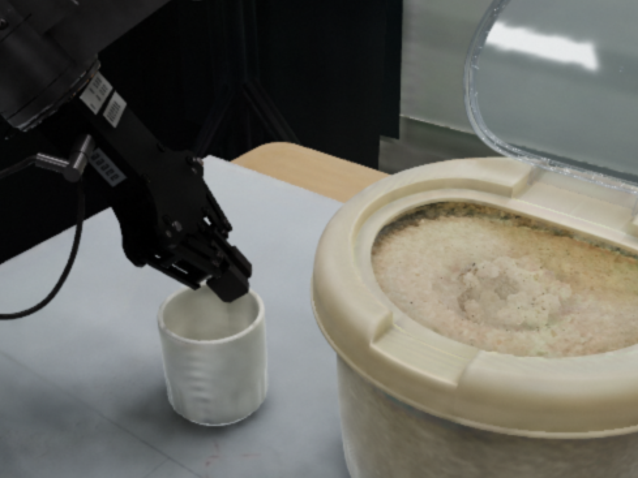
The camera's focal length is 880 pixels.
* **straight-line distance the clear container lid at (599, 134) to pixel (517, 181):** 4.8 cm.
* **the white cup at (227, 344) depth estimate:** 49.6 cm.
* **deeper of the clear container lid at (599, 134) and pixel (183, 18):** Pixel (183, 18).
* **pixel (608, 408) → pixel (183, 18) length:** 172.0 cm.
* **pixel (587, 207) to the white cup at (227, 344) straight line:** 20.9 cm.
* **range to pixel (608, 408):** 33.7 cm.
